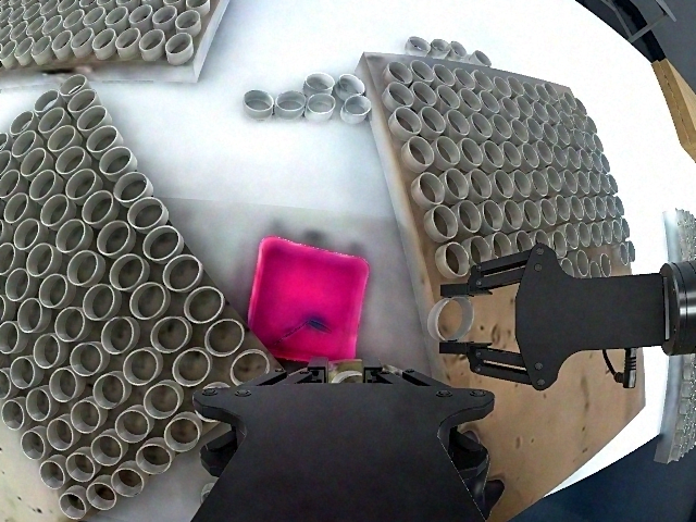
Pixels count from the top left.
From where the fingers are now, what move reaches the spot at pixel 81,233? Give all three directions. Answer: About 242 mm to the left, 84 mm up and 85 mm forward.
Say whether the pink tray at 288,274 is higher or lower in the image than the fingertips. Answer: The pink tray at 288,274 is higher in the image.
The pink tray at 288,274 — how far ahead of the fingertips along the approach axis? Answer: That'd be 164 mm.
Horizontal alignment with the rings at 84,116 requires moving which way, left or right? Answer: Looks like left.
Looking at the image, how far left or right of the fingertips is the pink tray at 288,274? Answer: Estimate: 55 mm to the left.
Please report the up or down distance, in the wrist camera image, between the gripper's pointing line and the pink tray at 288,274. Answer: Shift 50 mm up to line up.
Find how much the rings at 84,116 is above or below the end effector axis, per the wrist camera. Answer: Nudge it 202 mm up.
